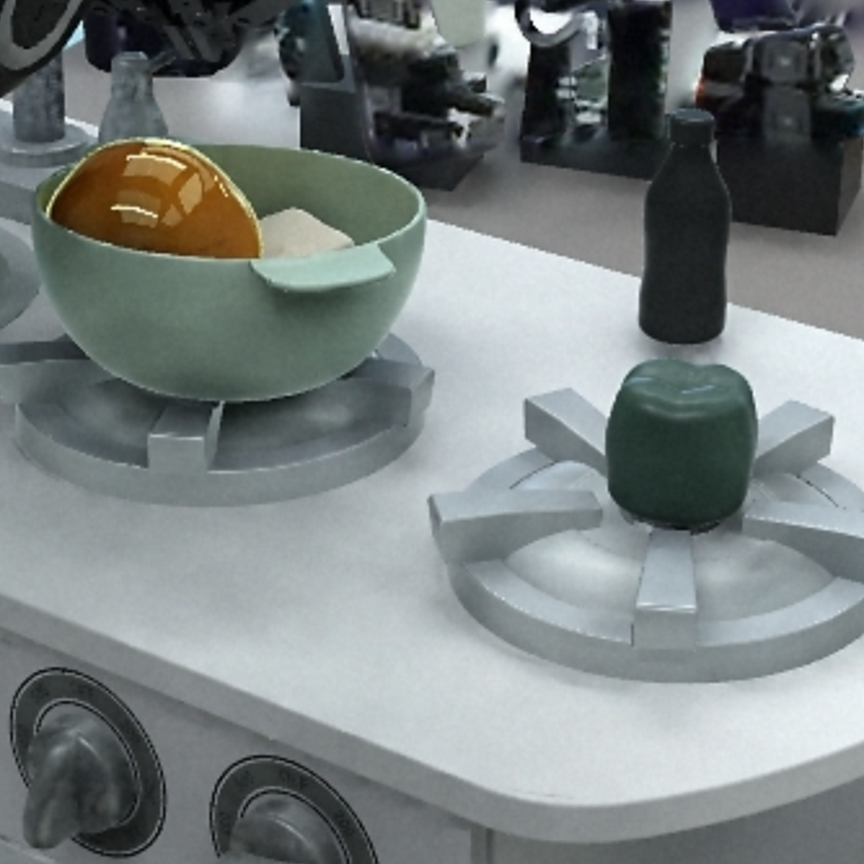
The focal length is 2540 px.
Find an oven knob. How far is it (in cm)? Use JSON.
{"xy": [65, 764], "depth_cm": 70.5}
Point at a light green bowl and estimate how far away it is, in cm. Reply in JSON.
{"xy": [306, 322], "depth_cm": 74.3}
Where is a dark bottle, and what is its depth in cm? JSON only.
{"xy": [679, 223], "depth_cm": 86.8}
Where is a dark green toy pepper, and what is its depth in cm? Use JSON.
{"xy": [681, 438], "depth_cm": 71.2}
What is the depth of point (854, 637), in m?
0.712
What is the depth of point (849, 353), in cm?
89.3
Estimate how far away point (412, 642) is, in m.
0.700
